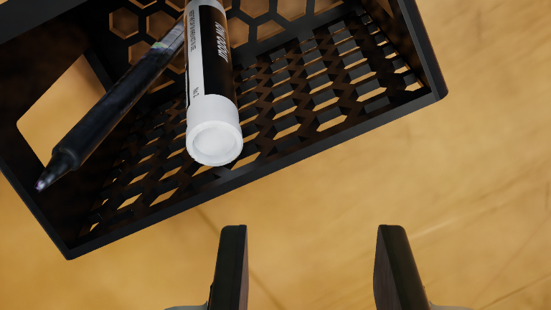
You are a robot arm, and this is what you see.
Q: What's the lateral misalignment of the black box at (31, 33) relative to the jaws? Answer in mm. Number only. Use signs: + is right.
A: -103
Q: Gripper pointing at the pen at (138, 82) with under 29 mm of offset from its axis? Answer yes or no.
A: No.
Q: How do I reposition the tool tip sideways and up or down so it's aimed at pixel (280, 52)? Answer in mm. Number only. Use signs: + is right and up.
A: [-7, 2]
Q: Could you work out how far sideways the hand needs to shift to line up with pixel (218, 36)? Answer in mm. Number only. Positive means right.
A: -31
Q: What's the remaining forward stroke to the black box at (31, 33)? Answer in mm. Number only.
A: 102
Q: Does pixel (435, 160) appear on the right-hand side relative to the gripper? Answer yes or no.
A: Yes.
